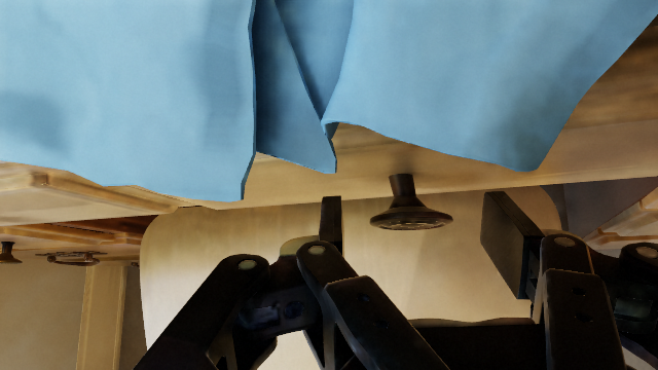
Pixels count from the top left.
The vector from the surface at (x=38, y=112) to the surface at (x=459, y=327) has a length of 11 centimetres.
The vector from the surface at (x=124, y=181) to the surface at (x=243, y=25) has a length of 4 centimetres.
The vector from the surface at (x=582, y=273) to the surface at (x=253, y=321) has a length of 8 centimetres.
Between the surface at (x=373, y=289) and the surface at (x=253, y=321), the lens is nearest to the surface at (x=373, y=289).
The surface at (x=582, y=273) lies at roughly 10 centimetres from the camera.
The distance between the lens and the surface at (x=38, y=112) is 10 centimetres.
